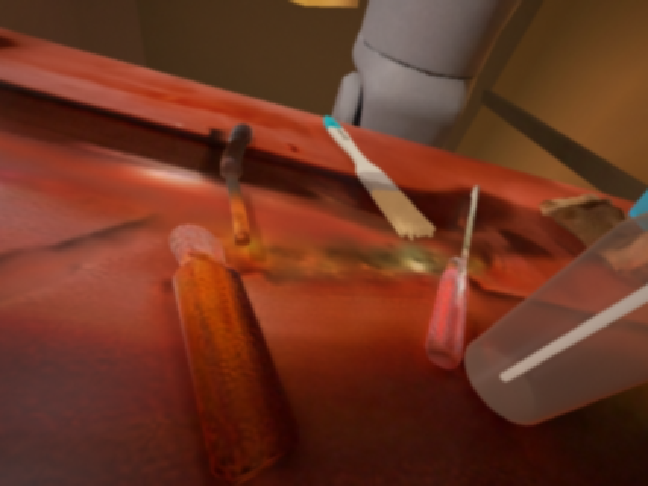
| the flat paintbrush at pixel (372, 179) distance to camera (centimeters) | 20 |
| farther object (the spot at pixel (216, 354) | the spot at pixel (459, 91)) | spot at pixel (459, 91) |
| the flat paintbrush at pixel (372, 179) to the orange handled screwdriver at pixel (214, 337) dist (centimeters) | 15 |
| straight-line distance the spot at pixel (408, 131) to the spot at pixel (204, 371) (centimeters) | 50 |
